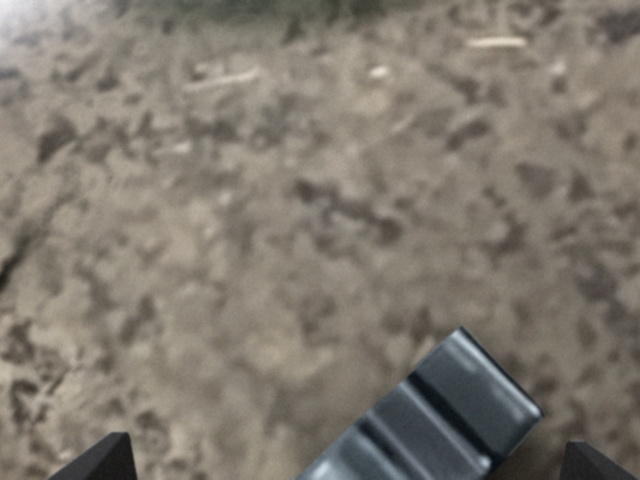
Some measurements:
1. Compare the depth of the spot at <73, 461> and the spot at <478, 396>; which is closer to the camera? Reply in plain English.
I'd say the spot at <73, 461>.
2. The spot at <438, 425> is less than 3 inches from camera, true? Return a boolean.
false
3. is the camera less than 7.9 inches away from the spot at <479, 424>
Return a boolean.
true
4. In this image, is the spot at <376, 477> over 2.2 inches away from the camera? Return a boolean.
true
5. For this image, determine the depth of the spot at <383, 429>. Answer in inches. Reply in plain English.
5.1 inches from the camera.
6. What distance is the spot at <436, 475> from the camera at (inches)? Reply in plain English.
Estimated at 5.0 inches.
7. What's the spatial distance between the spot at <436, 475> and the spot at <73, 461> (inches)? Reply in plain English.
Just about 2.7 inches.
